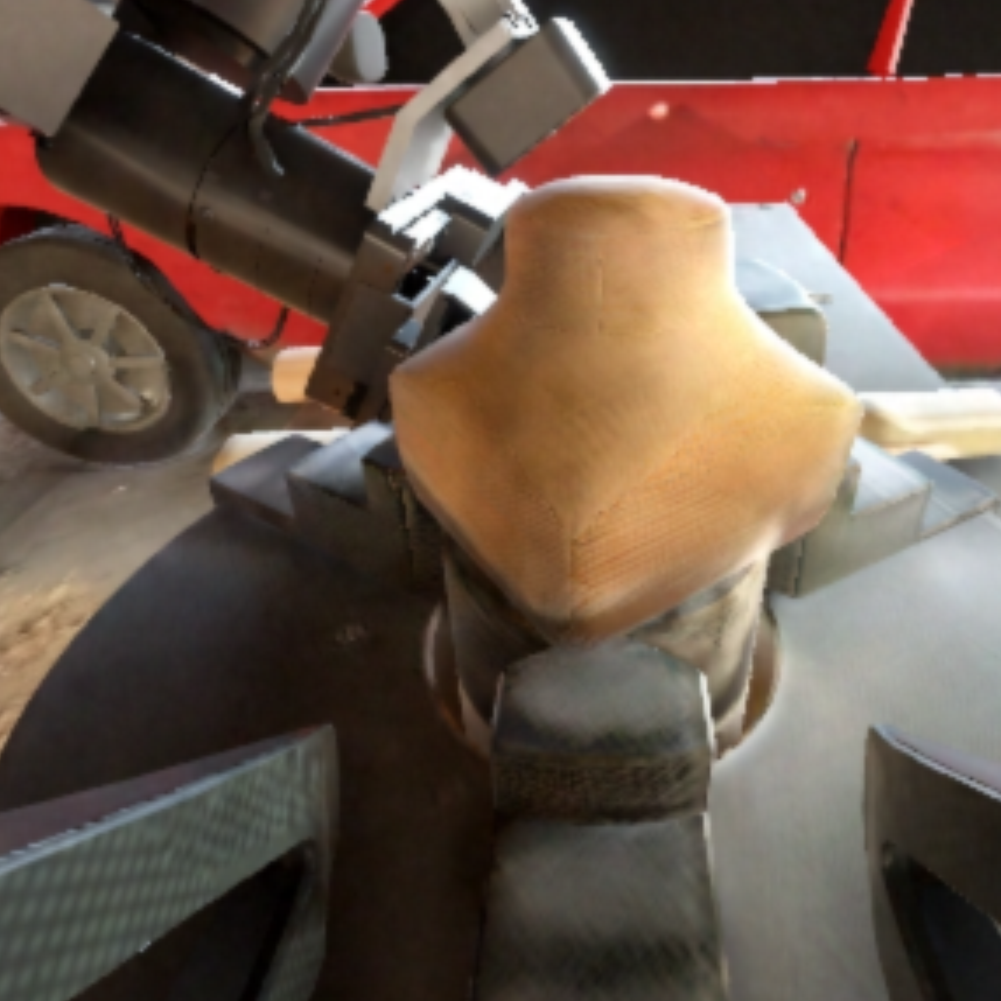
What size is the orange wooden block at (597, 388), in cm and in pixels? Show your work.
True span ≈ 5.0 cm
Endpoints: (507, 257), (727, 576)
Apparent span = sqrt((727 - 507)^2 + (576 - 257)^2) = 388 px
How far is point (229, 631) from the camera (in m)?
0.12
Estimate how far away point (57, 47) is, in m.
0.18
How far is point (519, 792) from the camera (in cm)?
7.5
